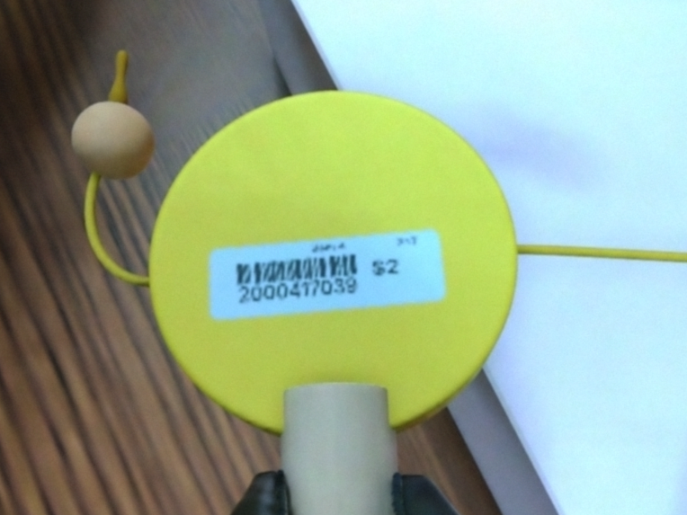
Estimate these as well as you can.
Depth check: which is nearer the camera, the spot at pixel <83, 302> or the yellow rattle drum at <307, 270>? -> The yellow rattle drum at <307, 270>, by the look of it.
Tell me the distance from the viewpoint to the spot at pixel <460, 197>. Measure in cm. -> Its depth is about 10.4 cm.
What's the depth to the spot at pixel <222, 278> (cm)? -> It's 10.3 cm away.
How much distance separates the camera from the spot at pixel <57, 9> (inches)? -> 11.0 in from the camera.
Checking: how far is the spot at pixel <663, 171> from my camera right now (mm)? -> Around 150 mm.
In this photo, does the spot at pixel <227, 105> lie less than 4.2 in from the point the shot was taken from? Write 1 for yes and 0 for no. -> 0
